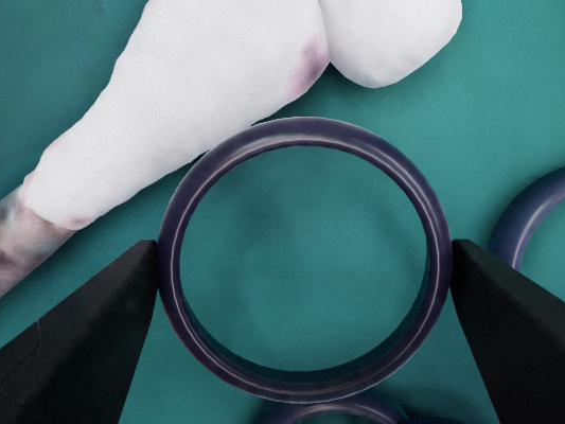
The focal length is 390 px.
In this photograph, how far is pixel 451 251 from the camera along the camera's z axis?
10.1cm

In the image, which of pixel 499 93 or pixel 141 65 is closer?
pixel 141 65

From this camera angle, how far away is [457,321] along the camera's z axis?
0.544ft

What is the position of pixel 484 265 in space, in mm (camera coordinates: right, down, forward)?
(47, 13, 91)

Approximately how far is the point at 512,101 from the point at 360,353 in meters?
0.119

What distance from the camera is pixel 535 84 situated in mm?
147

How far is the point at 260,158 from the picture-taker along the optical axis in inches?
5.95

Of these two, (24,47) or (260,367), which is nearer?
(260,367)

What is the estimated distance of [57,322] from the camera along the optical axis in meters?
0.072

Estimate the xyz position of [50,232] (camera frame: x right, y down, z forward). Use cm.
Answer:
(-8.1, 0.7, 13.4)

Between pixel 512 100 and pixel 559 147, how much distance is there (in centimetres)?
2.7

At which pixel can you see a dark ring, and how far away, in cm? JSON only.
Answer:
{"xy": [438, 260], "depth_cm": 9.9}

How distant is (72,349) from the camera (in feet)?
0.221

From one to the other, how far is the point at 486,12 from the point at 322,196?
9.0cm

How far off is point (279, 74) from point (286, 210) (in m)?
0.059

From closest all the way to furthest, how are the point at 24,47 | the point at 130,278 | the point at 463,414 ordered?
the point at 130,278
the point at 24,47
the point at 463,414

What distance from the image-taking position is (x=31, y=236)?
13.3 cm

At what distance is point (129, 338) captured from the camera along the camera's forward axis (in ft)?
0.290
